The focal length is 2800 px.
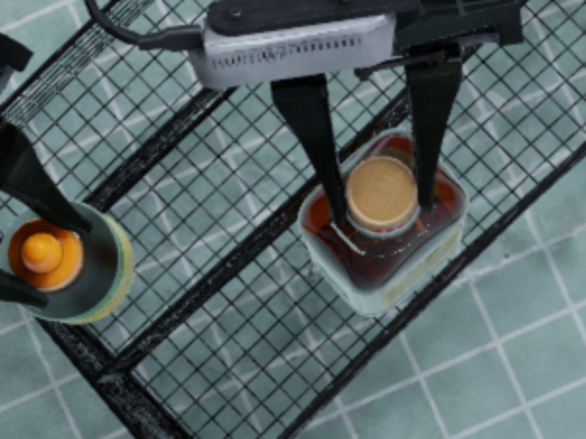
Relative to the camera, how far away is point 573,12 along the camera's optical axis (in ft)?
5.02

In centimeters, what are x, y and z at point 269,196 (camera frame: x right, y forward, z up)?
(-1.3, 157.5, 1.3)

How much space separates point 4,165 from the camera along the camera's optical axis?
1155 millimetres

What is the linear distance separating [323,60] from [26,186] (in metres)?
0.14

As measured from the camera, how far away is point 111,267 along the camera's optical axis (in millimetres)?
1267

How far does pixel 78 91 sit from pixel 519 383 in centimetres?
29.8

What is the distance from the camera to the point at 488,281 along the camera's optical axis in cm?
156.5

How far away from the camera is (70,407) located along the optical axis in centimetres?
157.1

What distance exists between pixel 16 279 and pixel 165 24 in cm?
41.5

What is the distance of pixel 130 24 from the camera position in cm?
158.5

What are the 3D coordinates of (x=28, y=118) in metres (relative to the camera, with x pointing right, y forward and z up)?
(-0.150, 1.583, 0.057)

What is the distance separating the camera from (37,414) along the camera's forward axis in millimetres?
1571

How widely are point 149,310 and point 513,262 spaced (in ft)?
0.67

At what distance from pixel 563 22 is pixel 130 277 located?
326mm

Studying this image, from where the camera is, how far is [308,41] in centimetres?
116.0

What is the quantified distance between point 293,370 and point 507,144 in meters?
0.17

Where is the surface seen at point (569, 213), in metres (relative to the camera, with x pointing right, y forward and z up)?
(0.154, 1.565, 0.003)

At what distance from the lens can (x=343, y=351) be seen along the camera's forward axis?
1.57 metres
